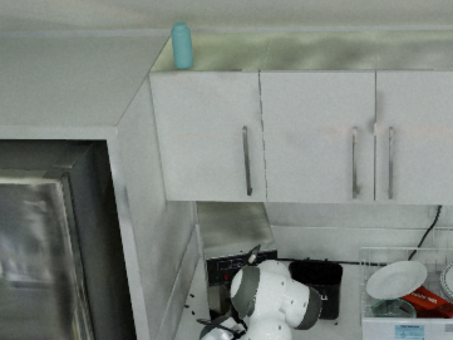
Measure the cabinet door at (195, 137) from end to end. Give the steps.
Actual span: about 33.5 cm
Edges: (158, 140), (263, 133)
Apparent span = sqrt((263 - 158)^2 + (140 - 133)^2) = 105 px
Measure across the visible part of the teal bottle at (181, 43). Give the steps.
Actual span: about 14.4 cm
Edges: (179, 21), (185, 68)
Apparent span = sqrt((185 - 179)^2 + (68 - 21)^2) = 47 px
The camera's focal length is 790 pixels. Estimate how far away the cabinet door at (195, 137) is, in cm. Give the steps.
Distance = focal length * actual span / apparent span = 790 * 33.5 / 105 = 252.0 cm
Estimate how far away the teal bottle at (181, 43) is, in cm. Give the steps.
Distance = focal length * actual span / apparent span = 790 * 14.4 / 47 = 242.0 cm
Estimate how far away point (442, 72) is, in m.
2.252
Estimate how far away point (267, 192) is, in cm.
251.0
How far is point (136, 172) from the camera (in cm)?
225.4
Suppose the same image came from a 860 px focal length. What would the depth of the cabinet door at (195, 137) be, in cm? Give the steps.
Distance = focal length * actual span / apparent span = 860 * 33.5 / 105 = 274.4 cm
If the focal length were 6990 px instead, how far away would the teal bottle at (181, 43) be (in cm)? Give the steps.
Distance = focal length * actual span / apparent span = 6990 * 14.4 / 47 = 2141.6 cm
